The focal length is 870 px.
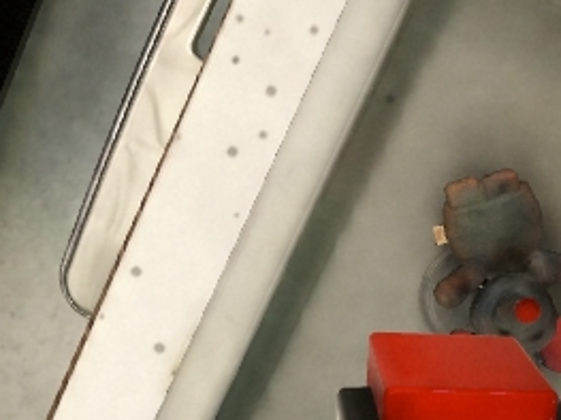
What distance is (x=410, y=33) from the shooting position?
29.0 cm

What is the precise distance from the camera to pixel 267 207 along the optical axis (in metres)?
0.230

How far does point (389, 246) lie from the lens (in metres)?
0.306

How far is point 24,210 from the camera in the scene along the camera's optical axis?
81.3 centimetres

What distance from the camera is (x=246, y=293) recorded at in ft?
0.770

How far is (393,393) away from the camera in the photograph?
0.143 metres

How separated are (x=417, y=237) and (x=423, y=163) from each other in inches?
1.05

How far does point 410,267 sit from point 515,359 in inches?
5.87

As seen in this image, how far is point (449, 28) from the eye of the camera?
0.951 feet

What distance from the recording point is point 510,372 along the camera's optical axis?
152mm

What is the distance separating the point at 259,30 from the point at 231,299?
0.235ft

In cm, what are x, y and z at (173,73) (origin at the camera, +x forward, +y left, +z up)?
(35.2, 4.3, 5.5)

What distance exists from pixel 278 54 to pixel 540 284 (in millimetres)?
130

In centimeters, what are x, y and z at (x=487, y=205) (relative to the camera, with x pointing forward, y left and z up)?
(28.4, -6.8, 0.1)
